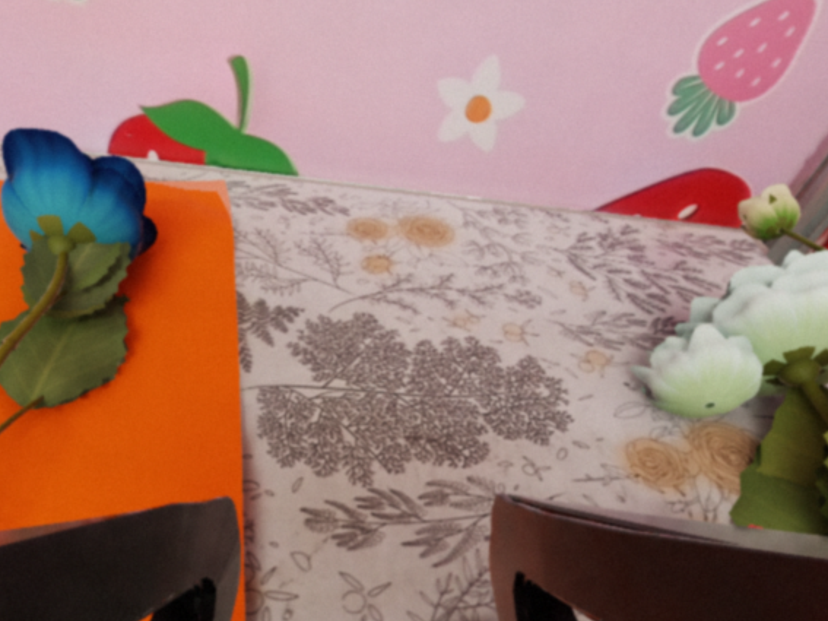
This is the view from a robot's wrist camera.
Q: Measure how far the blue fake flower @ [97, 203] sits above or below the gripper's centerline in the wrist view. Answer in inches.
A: Looks like 2.9 inches up.
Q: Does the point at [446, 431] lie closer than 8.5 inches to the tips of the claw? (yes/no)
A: Yes.
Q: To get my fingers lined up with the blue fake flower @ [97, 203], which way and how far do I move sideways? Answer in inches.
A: Looks like 5.1 inches left.
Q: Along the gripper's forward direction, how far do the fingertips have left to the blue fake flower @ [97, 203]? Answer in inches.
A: Roughly 7.1 inches ahead of the tips.
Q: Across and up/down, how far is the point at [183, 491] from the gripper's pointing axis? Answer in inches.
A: You'd move 2.7 inches left and 1.5 inches down.
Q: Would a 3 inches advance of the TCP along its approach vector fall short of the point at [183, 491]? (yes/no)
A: Yes.
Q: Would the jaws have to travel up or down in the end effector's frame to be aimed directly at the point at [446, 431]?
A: Move the gripper down.
